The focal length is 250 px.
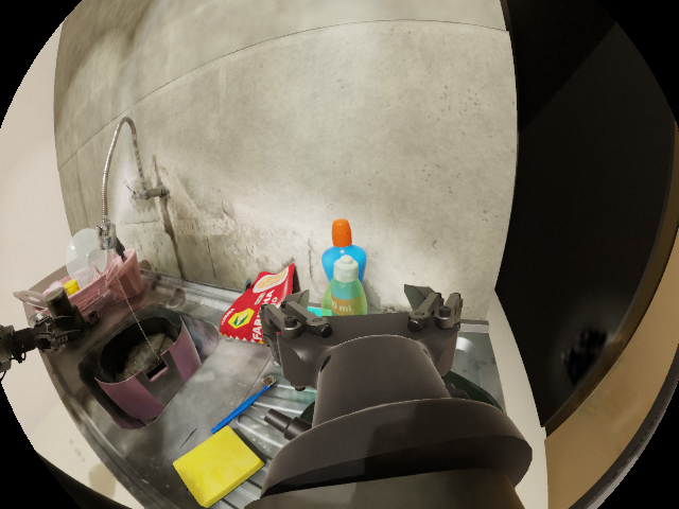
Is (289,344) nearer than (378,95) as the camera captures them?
Yes

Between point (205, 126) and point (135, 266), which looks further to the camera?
point (135, 266)

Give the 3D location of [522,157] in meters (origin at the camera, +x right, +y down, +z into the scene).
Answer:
(1.363, -0.723, 1.410)

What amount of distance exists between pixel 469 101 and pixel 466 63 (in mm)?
73

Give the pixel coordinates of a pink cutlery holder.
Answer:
(126,268)

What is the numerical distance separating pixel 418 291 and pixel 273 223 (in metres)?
0.406

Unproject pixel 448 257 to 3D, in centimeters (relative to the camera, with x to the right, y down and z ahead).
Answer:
(20.8, 0.5, 44.6)

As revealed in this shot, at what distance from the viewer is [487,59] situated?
0.928 feet

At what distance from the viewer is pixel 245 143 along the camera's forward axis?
463mm

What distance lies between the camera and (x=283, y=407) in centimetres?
35.0

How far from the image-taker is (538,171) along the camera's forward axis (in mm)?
1195

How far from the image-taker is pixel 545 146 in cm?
105.8

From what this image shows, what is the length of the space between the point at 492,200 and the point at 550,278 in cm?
117.6

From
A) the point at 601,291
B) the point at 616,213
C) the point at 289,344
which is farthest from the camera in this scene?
the point at 601,291

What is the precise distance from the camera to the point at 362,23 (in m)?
0.312

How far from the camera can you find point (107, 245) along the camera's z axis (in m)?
0.346

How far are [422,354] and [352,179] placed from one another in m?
0.397

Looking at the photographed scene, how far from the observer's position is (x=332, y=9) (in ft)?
1.007
